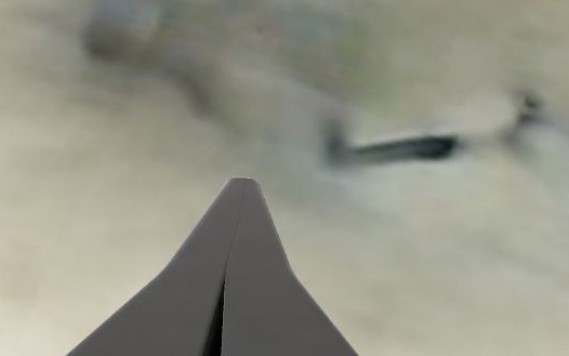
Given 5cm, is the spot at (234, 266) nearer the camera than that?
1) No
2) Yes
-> 1) No
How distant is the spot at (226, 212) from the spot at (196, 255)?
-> 1.4cm
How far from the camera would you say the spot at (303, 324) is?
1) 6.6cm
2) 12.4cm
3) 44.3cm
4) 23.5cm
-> 1) 6.6cm
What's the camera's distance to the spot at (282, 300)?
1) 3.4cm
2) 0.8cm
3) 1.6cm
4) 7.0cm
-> 4) 7.0cm
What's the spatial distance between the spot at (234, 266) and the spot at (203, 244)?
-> 0.7cm
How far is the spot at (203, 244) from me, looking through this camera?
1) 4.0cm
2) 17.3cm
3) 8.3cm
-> 3) 8.3cm
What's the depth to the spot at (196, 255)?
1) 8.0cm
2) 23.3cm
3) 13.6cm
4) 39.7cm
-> 1) 8.0cm
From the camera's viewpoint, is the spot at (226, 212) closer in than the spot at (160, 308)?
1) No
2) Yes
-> 1) No
